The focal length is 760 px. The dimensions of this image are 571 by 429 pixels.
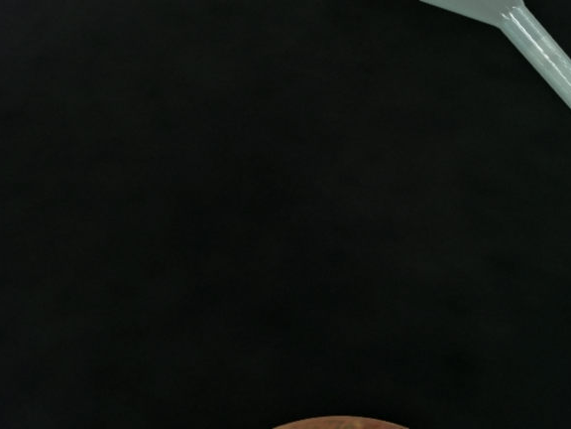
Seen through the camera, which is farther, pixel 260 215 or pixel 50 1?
pixel 50 1

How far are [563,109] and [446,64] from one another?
45 millimetres

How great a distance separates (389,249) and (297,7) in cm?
12.2

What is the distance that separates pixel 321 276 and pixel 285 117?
2.64 inches

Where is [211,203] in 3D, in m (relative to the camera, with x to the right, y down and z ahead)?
(-0.023, -0.004, 0.240)

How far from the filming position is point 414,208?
23.8 centimetres

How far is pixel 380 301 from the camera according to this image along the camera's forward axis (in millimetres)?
217

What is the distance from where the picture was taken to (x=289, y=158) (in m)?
0.252

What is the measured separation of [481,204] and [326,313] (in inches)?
2.52

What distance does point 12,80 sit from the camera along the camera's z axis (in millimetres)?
277

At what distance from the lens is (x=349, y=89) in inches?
10.73

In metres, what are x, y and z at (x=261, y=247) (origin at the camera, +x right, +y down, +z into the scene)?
(-0.007, 0.010, 0.229)

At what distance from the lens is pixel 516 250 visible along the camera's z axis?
22.8cm

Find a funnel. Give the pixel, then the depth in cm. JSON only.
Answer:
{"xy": [566, 84], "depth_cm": 25.7}

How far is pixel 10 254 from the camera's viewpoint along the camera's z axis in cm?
22.9

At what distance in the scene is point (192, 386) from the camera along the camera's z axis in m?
0.201

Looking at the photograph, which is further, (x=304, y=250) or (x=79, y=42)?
(x=79, y=42)

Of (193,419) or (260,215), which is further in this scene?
(260,215)
